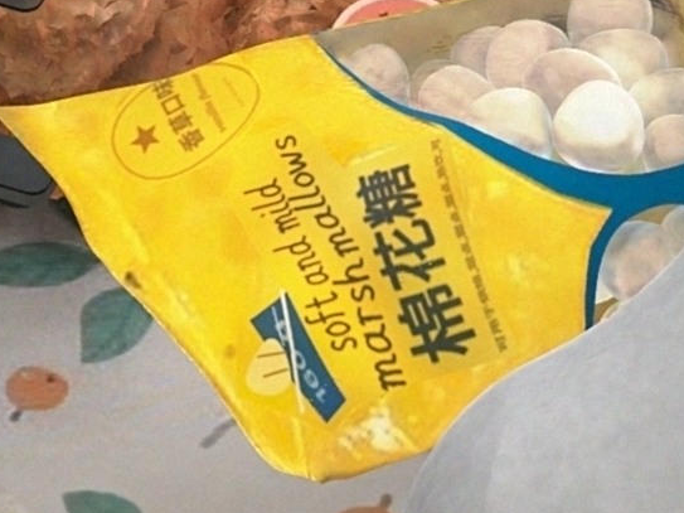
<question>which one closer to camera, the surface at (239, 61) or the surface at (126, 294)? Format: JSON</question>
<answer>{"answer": "surface at (239, 61)"}</answer>
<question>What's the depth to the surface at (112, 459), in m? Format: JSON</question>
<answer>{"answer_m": 1.50}</answer>
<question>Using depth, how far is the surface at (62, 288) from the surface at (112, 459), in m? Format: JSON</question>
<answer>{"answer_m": 0.09}</answer>
